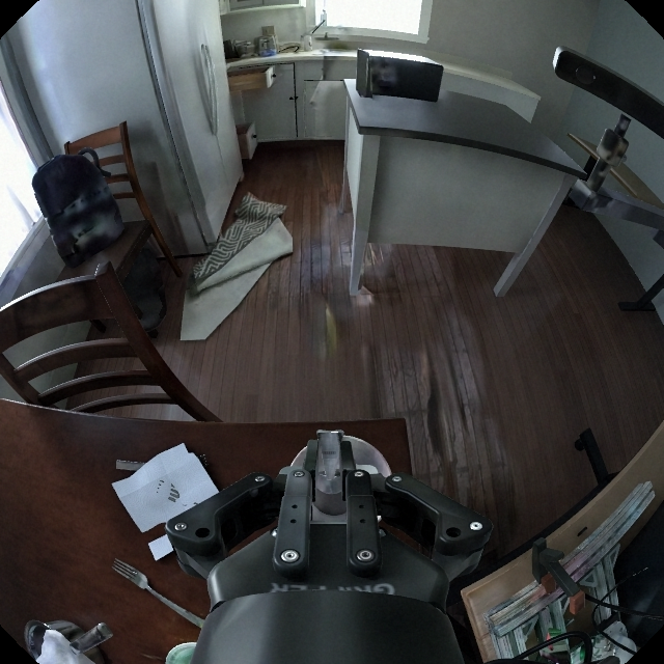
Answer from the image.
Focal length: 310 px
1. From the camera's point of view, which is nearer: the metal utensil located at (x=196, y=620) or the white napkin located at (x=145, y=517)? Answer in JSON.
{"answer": "metal utensil"}
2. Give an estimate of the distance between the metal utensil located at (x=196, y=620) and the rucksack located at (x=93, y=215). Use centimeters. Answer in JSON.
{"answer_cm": 141.6}
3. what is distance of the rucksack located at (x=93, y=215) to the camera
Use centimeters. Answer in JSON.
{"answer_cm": 96.0}
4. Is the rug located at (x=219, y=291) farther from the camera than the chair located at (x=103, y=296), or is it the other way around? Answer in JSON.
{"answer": "rug"}
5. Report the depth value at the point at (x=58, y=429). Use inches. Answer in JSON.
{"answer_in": 16.2}
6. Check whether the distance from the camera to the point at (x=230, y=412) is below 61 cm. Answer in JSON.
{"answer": false}
